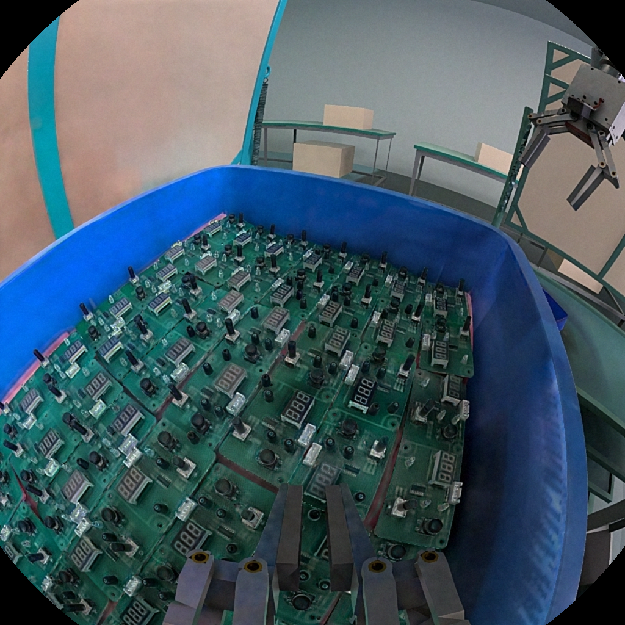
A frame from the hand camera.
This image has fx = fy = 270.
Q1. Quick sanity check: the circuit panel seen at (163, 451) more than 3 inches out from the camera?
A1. yes

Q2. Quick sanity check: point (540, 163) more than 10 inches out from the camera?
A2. yes

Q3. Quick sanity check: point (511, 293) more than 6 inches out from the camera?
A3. yes

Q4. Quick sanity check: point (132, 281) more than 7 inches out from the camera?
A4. yes

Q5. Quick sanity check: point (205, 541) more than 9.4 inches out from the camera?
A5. no

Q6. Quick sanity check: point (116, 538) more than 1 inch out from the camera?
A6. yes

